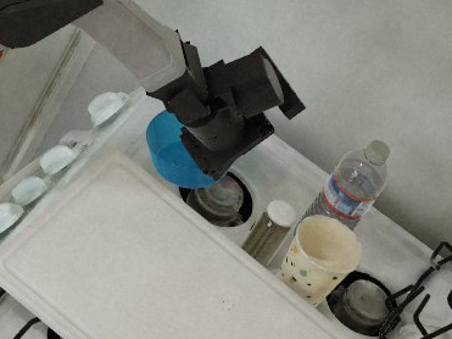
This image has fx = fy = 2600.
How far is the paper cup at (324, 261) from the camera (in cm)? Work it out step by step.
Physical size ≈ 7.8 cm
Edge pixels: (294, 237), (344, 277)
Apparent size = √((344 - 294)² + (277 - 237)²) = 64 px
Distance = focal length · physical size / apparent size = 2600 · 7.8 / 64 = 316.9 cm
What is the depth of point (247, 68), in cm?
301.9
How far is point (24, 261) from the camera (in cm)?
303.3
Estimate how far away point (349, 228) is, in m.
3.19
